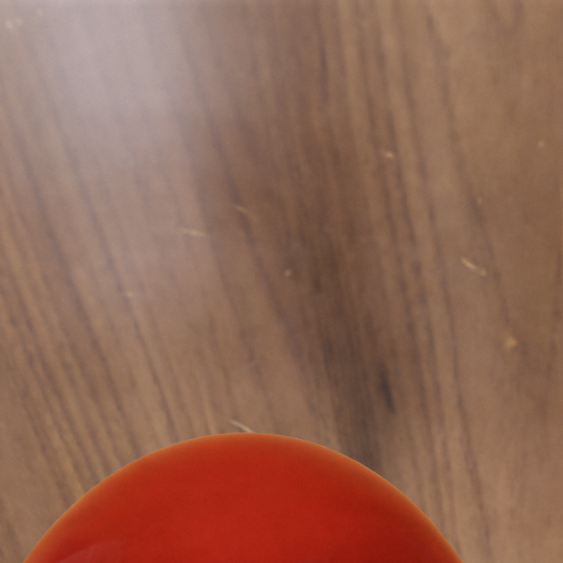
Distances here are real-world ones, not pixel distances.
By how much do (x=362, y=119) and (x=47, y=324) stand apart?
0.367 feet

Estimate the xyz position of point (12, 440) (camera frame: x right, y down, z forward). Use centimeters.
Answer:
(-8.8, 5.2, 21.0)

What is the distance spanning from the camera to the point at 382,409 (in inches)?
8.18

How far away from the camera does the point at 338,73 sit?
17.1cm

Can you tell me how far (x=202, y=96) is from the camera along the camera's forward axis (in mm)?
173

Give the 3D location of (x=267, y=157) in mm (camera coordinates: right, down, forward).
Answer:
(-4, -35, 179)

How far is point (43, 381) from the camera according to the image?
0.20 metres

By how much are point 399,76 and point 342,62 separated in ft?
0.05

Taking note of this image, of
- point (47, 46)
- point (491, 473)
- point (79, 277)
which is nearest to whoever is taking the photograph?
point (47, 46)

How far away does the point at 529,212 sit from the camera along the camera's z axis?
0.18 metres

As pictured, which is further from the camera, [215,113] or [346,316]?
[346,316]

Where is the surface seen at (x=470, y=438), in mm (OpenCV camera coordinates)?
(63, 52, 212)

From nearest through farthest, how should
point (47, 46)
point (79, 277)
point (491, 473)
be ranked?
point (47, 46) → point (79, 277) → point (491, 473)

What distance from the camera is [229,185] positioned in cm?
18.1

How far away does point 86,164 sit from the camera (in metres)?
0.18

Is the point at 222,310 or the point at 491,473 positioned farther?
the point at 491,473

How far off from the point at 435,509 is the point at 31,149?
0.17 meters

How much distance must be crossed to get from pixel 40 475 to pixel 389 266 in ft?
0.44

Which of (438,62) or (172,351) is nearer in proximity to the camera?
(438,62)

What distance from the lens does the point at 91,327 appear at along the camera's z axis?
196mm

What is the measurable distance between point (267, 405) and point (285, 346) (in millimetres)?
22

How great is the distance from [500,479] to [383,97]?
5.28 inches

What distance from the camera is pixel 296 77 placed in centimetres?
17.1
